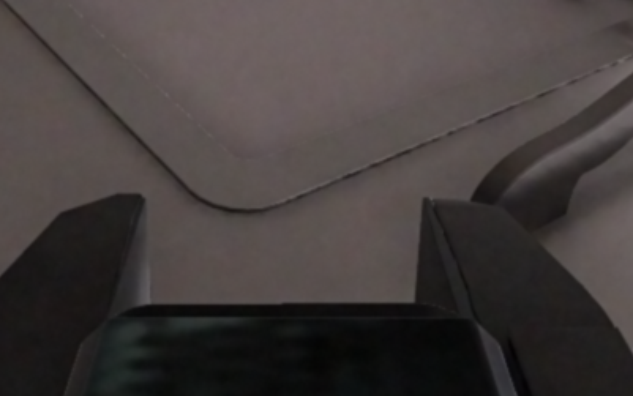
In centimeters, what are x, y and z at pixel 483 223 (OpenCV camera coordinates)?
(2.2, 0.3, 12.0)

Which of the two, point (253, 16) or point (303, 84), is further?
point (253, 16)

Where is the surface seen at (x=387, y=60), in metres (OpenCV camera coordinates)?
(0.020, -0.039, 0.248)

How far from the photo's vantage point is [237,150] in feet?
0.684

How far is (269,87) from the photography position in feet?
0.758

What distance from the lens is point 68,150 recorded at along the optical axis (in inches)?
7.73

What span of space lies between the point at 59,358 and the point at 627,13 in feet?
0.811

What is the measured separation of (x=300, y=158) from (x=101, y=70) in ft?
0.193

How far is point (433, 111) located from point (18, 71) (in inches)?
4.11

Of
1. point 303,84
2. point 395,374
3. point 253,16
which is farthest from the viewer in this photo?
point 253,16

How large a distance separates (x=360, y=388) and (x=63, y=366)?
4.6 cm

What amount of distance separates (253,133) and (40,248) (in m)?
0.109

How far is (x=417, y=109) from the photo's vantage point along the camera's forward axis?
0.222m

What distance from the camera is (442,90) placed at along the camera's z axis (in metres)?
0.231

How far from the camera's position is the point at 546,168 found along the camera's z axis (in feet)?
0.586

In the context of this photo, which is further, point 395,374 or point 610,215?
point 610,215

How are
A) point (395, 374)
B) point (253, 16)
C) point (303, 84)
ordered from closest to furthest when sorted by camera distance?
point (395, 374) < point (303, 84) < point (253, 16)

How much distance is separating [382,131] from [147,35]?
76mm

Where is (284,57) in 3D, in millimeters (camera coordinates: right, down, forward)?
(-9, -39, 244)

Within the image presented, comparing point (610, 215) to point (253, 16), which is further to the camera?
point (253, 16)

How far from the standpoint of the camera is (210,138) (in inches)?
8.01

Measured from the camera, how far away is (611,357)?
0.090 metres

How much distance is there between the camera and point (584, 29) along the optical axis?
0.907ft
